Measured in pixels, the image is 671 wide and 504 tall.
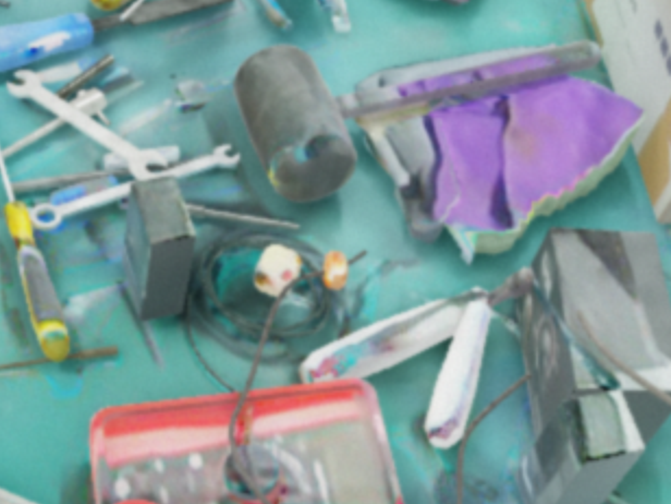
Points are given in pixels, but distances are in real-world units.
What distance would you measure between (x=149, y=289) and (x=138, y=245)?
0.093 ft

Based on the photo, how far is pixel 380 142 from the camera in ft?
3.313

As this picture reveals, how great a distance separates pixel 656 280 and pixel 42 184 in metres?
0.412

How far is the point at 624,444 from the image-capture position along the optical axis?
80.8 cm

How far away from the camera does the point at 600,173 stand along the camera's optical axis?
1.029 m

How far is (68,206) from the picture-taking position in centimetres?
93.6

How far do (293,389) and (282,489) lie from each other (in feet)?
0.213

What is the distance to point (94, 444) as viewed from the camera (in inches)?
32.89

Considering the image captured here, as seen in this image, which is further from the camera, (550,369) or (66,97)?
(66,97)

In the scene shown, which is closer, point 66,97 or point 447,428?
point 447,428

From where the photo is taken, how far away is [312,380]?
89.1 cm

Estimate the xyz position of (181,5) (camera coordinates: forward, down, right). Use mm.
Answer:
(1065, -186, -116)

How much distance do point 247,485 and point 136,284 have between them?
157 mm

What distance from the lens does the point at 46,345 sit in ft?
2.882

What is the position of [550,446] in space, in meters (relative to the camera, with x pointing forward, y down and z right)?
(0.843, 0.117, 0.129)

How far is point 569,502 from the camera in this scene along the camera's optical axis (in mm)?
852
